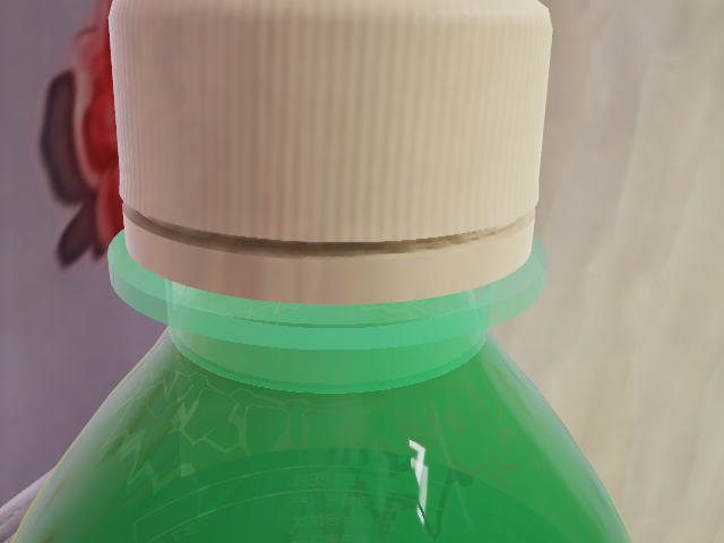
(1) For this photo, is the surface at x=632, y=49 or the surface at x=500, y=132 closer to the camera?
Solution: It's the surface at x=500, y=132.
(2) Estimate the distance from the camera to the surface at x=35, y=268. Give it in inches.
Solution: The surface at x=35, y=268 sits about 9.7 inches away.
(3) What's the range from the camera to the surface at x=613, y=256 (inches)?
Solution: Maybe 4.4 inches.
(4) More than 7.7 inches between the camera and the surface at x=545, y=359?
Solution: no
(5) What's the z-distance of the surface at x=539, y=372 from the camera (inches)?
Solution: Estimated at 4.9 inches.
